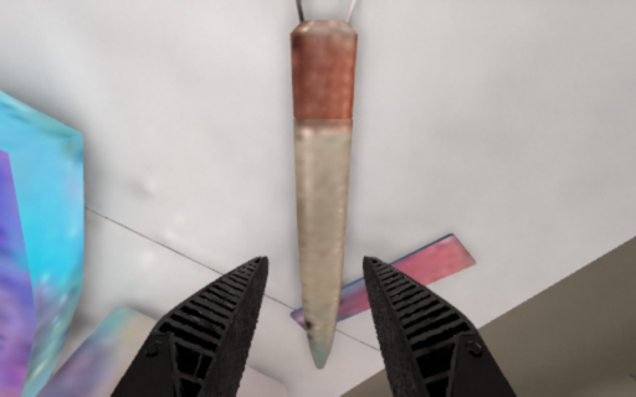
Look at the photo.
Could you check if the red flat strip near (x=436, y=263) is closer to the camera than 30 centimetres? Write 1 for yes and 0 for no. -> 1
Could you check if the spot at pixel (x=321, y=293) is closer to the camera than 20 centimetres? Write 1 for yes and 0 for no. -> 1
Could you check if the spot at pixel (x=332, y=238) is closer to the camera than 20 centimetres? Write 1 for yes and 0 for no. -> 1
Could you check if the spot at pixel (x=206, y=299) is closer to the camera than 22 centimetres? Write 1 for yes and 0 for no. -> 1
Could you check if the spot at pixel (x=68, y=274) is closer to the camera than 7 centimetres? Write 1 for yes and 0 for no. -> 0
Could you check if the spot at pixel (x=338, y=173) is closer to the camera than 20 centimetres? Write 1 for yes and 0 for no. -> 1
